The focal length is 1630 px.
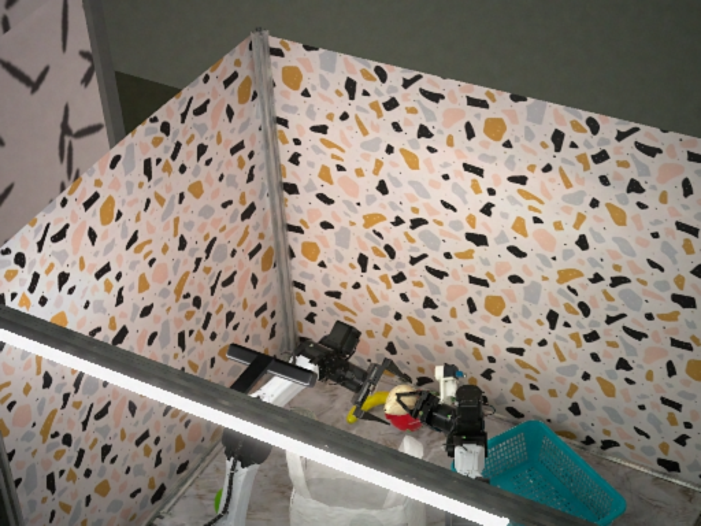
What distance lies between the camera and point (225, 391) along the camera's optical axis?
274.2 centimetres

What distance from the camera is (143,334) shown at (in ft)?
12.03

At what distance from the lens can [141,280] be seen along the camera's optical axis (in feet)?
11.82

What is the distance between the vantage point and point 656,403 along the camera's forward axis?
374.2 centimetres

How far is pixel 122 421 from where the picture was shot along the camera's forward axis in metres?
3.68

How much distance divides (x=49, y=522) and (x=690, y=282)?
58.15 inches

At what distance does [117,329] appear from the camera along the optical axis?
356.9 centimetres

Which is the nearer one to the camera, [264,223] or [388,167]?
[388,167]

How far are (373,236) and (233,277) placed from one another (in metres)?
0.35

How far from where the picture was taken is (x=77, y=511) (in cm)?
361.3

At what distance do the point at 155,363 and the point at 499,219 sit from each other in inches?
44.27

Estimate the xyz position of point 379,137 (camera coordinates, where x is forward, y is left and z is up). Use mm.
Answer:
(3694, -67, 285)

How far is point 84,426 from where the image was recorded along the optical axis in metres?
3.55

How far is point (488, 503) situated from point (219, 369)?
5.169 feet

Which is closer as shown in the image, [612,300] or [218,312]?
[612,300]

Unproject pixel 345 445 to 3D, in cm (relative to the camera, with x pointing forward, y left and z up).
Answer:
(262.6, 0.8, -29.5)

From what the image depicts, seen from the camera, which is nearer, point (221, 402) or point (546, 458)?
point (221, 402)
